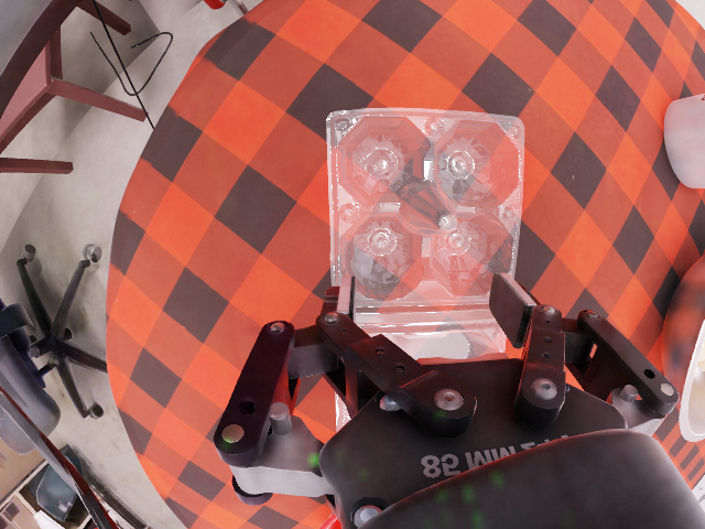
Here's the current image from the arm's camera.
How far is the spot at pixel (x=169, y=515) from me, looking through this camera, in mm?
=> approximately 1209mm
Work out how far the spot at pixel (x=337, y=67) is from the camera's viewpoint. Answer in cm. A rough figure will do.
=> approximately 19cm
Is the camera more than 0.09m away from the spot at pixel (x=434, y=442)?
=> no
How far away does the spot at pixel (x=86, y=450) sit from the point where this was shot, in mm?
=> approximately 1153mm
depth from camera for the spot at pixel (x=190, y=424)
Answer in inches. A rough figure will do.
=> approximately 9in
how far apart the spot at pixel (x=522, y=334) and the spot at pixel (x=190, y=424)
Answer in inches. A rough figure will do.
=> approximately 10in
